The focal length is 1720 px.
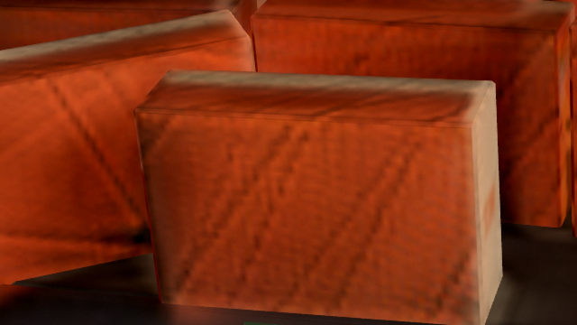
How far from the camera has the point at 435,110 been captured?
538 mm

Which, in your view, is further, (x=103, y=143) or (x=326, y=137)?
(x=103, y=143)

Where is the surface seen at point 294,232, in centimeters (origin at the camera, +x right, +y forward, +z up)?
(0.2, 56.2, -2.3)

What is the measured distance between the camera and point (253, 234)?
567 mm

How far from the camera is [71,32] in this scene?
0.649 metres

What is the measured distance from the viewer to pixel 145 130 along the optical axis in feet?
1.842

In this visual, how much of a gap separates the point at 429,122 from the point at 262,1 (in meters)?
0.149

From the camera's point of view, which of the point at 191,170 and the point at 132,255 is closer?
the point at 191,170

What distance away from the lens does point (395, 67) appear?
0.608 meters

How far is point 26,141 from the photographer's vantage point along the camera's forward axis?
1.941 ft

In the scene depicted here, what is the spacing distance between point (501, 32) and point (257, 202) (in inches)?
4.10

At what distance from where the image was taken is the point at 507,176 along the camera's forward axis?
611mm

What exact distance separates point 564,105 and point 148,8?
15.7cm

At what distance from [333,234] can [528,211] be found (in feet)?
0.298

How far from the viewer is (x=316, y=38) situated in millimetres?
614

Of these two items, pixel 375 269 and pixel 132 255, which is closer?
pixel 375 269

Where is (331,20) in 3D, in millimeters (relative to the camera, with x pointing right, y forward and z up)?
(15, 609, 50)
